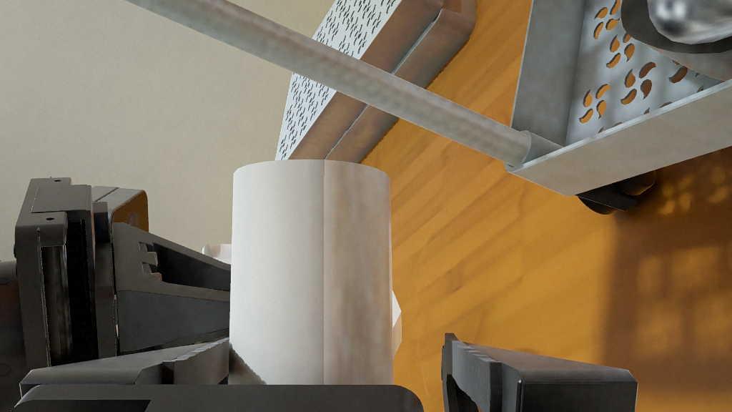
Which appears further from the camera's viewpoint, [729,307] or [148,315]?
[729,307]

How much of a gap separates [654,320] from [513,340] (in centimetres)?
10.6

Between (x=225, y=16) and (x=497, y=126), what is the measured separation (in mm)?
129

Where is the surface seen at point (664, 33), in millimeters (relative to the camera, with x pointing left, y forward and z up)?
(-99, 233, 57)

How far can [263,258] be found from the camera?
0.567ft

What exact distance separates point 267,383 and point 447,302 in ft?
1.135

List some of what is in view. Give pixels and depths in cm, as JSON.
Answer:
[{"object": "tube", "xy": [342, 74], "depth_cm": 29.2}]

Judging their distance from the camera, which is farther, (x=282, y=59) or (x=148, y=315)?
(x=282, y=59)

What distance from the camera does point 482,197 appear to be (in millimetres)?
506

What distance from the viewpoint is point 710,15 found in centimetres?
21.5

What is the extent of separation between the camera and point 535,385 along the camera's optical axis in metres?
0.124

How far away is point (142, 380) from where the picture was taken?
12.8cm

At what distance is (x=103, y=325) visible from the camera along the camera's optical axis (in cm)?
21.5

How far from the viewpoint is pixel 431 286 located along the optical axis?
0.532 metres

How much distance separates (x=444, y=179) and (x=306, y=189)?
0.407 m

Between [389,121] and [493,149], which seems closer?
[493,149]

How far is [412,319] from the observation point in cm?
54.3

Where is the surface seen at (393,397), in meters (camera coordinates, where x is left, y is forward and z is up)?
(-0.005, 0.119, -0.032)
